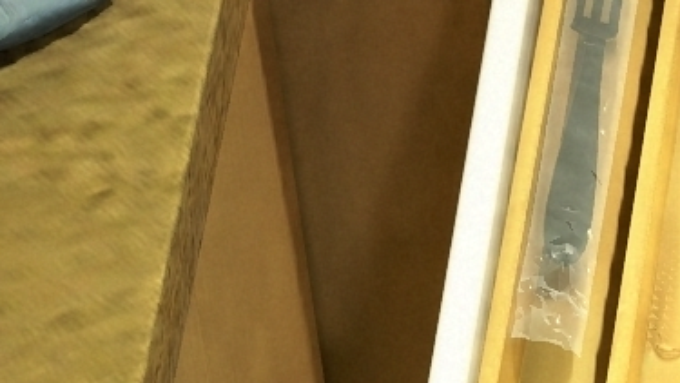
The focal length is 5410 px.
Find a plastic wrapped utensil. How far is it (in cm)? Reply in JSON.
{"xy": [559, 249], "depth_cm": 183.4}
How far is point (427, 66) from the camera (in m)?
2.07
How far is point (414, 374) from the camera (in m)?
2.21
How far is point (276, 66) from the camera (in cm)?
207.3
